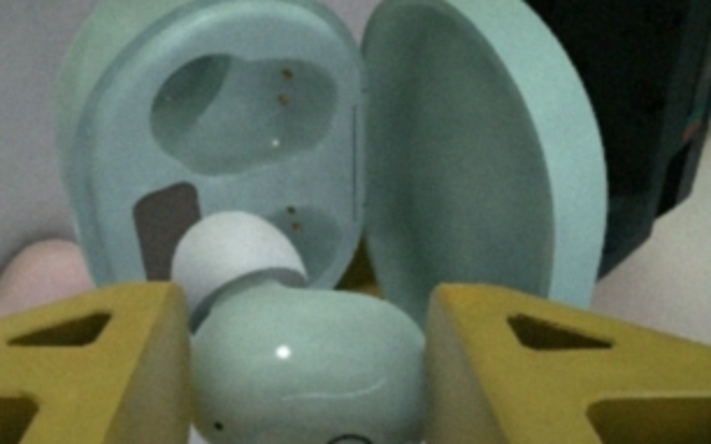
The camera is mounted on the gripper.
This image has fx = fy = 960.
how far is it the spot at pixel column 375, row 96 to the mint earbud seen at column 312, row 363
(Unit: cm)
Answer: 6.2
how far is it the spot at pixel column 328, row 17 to the spot at pixel column 707, row 226
(Unit: cm)
Answer: 66.8
how far is it the spot at pixel column 91, row 94 to the spot at pixel column 82, row 187
(Unit: cm)
Answer: 1.2
how far is it the spot at pixel column 549, row 10 to the spot at pixel column 428, row 152
(Unit: cm)
Answer: 5.3
What's the z-distance of the mint earbud seen at column 312, row 363 from the camera (cm)?
Answer: 7.6
Depth reading at the spot at pixel column 328, row 17 (cm)?
Answer: 11.6
Which sits closer to the camera, the spot at pixel column 375, row 96 or the spot at pixel column 91, row 94, in this frame?
Answer: spot at pixel column 91, row 94
